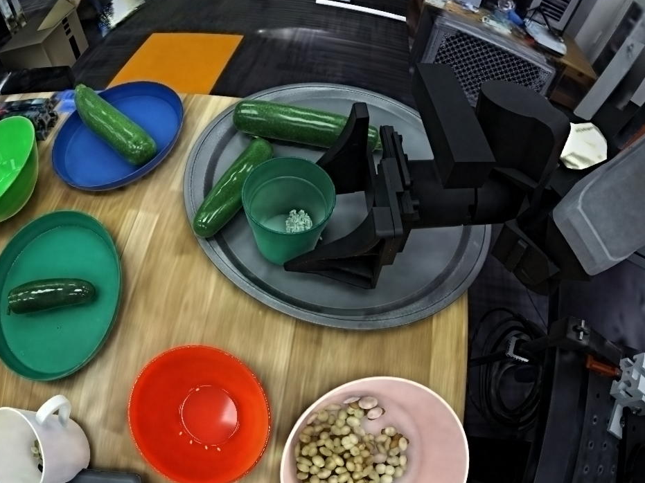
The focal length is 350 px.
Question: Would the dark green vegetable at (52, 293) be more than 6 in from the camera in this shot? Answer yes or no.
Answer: Yes.

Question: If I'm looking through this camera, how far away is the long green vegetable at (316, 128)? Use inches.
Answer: 14.5

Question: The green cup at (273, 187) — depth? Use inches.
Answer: 12.2

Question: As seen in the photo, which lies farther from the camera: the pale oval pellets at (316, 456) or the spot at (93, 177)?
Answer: spot at (93, 177)

